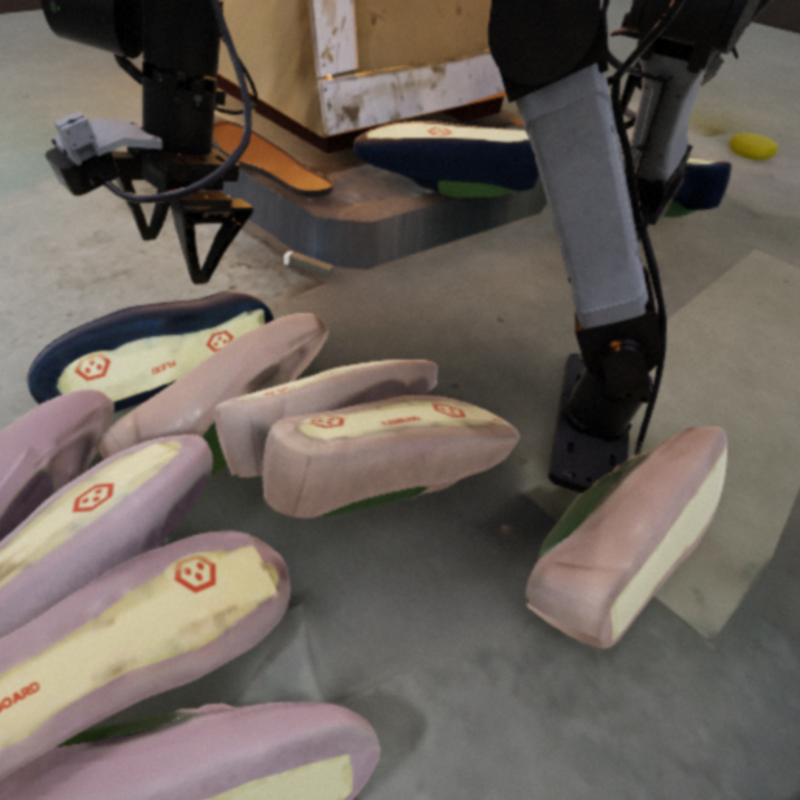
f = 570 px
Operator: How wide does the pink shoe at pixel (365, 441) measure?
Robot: 8.8 cm
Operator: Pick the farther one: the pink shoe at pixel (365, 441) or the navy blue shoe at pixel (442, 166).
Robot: the navy blue shoe
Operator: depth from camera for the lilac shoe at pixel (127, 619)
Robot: 34.7 cm
